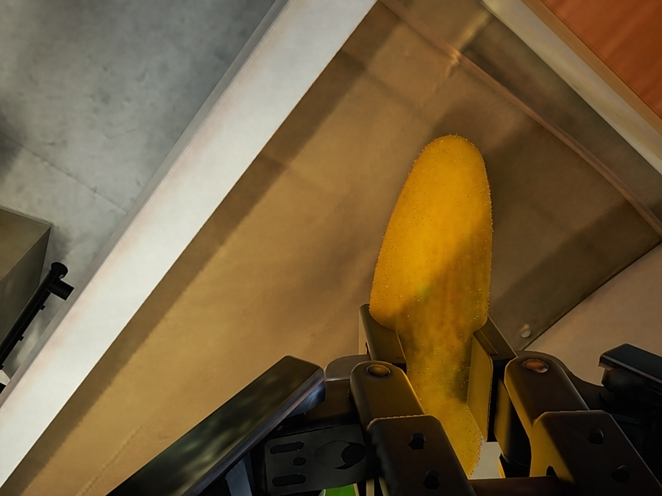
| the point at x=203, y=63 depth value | 64 cm. |
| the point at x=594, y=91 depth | 14 cm. |
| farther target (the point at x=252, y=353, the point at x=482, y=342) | The point at x=252, y=353. |
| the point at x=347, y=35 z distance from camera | 10 cm. |
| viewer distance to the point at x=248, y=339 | 22 cm. |
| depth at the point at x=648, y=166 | 19 cm. |
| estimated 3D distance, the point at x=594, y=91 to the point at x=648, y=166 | 7 cm. |
